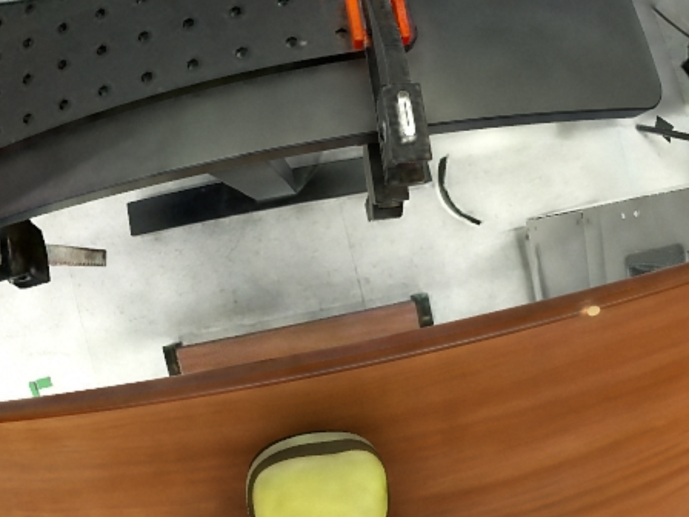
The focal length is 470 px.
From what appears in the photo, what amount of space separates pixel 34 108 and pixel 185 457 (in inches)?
7.95

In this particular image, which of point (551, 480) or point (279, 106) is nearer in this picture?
point (551, 480)

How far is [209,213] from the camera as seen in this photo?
878 millimetres

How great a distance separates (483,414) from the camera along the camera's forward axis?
0.18m

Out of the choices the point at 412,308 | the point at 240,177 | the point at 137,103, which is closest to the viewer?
the point at 137,103

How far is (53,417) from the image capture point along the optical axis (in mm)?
178

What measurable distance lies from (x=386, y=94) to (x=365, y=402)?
0.407ft

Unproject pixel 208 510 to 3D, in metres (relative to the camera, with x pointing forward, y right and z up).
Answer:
(0.180, -0.059, -0.110)

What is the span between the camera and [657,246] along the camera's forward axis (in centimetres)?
45.8

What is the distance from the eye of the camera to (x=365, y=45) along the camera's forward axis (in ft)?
0.68

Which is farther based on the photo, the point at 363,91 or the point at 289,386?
the point at 363,91

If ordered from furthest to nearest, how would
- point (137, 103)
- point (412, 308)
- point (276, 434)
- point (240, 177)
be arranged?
point (412, 308), point (240, 177), point (137, 103), point (276, 434)

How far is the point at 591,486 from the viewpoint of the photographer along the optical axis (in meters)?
0.19

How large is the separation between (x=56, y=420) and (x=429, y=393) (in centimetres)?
16.8

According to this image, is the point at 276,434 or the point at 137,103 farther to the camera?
the point at 137,103

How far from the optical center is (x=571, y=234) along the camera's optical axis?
0.68m

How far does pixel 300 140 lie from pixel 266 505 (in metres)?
0.17

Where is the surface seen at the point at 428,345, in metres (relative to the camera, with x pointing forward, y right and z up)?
(0.185, 0.034, -0.035)

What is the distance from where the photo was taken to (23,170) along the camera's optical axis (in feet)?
0.73

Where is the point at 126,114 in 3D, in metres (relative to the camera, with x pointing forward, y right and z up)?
(0.225, -0.115, 0.078)

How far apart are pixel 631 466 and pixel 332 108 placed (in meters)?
0.23

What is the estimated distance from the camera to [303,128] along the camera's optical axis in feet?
0.74

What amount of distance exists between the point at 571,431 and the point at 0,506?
28.9 cm
